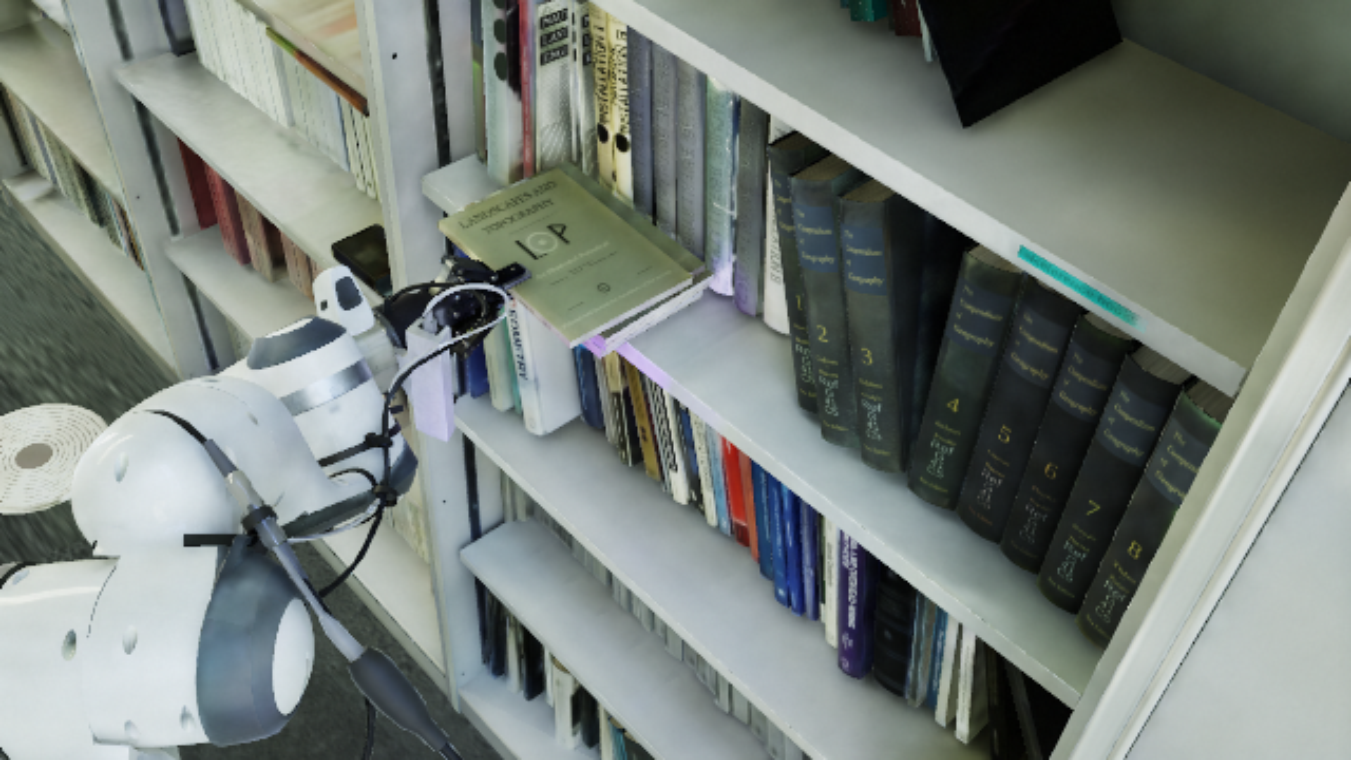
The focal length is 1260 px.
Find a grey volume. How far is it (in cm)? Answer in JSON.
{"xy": [663, 224], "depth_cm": 142.9}
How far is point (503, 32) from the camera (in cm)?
136.6
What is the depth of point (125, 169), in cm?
238.8
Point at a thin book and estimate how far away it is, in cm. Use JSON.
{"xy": [579, 256], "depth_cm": 135.2}
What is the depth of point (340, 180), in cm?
206.8
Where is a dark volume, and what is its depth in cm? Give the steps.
Position in the image: (984, 296)
Edge pixels: (935, 367), (993, 385)
Span in pixels = sqrt((993 - 935)^2 + (385 - 367)^2) = 61 px
Real span ≈ 5.3 cm
Distance from the camera = focal length * real span / span in pixels = 1260 * 5.3 / 61 = 109.5 cm
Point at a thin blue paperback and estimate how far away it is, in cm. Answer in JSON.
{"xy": [792, 545], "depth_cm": 150.4}
